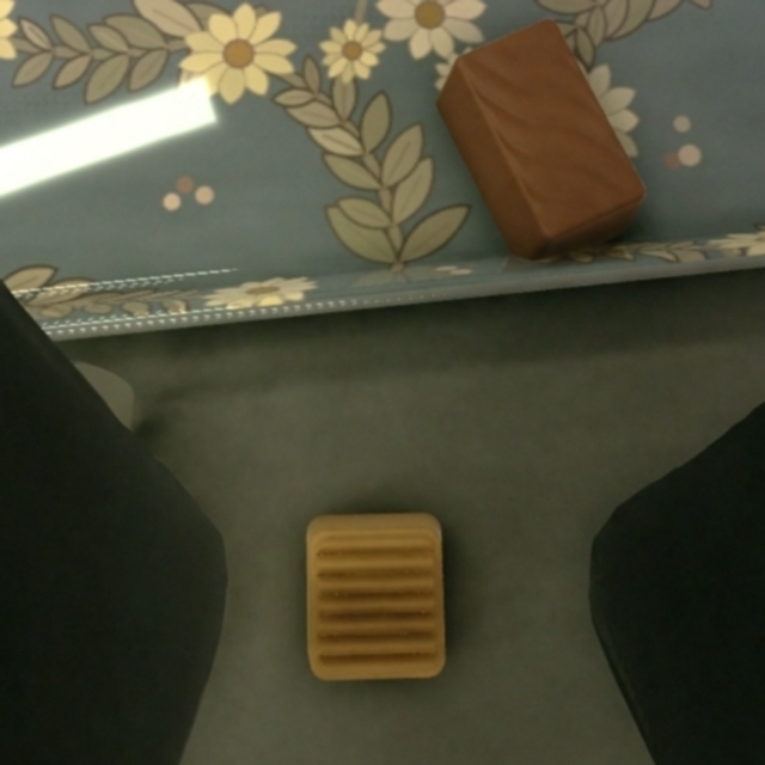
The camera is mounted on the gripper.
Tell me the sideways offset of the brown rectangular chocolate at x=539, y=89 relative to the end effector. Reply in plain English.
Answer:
I need to move sideways to line up with the brown rectangular chocolate at x=539, y=89, and the move is 0.8 in right.
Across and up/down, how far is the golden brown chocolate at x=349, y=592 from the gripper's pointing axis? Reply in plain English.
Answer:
In the gripper frame, pointing the fingers straight at the golden brown chocolate at x=349, y=592 calls for a shift of 0.3 in left and 0.8 in down.
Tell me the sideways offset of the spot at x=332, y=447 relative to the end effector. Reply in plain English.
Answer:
I need to move sideways to line up with the spot at x=332, y=447, and the move is 0.5 in left.
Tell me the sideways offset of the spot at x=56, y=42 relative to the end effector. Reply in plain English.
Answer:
I need to move sideways to line up with the spot at x=56, y=42, and the move is 2.4 in left.
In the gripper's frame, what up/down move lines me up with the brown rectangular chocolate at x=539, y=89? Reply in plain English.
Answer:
For the arm to point straight at the brown rectangular chocolate at x=539, y=89, its up/down shift in the gripper's own frame is 2.1 in up.
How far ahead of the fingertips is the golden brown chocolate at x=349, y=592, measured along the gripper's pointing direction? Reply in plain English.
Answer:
The forward distance from the fingertips along the gripper's axis to the golden brown chocolate at x=349, y=592 is 0.6 in.
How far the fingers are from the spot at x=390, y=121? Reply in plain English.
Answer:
The spot at x=390, y=121 lies roughly 3.0 in from the fingertips.
